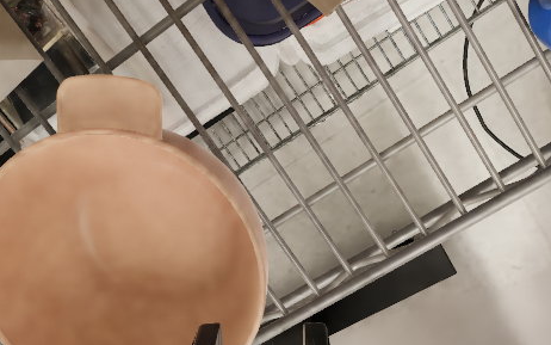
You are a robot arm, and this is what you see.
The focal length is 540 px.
Question: Which is closer to where the photo was taken from, the spot at (387, 100) or the spot at (4, 325)?
Answer: the spot at (4, 325)

Question: How far away does the spot at (61, 215) sit from the point where this was shot? (in mm)
Answer: around 255 mm

Question: Between the spot at (329, 232) and the spot at (61, 215), what's the distance? (in mm)
Answer: around 812 mm

Question: Roughly how far is the spot at (387, 100) from the spot at (391, 117) in the actual scene? (in mm)
Answer: around 31 mm

Question: Q: distance between the spot at (283, 152) and the spot at (4, 325)? (in mm)
Answer: around 794 mm

Question: between the spot at (179, 299) and the spot at (283, 152) which is further from camera
Answer: the spot at (283, 152)

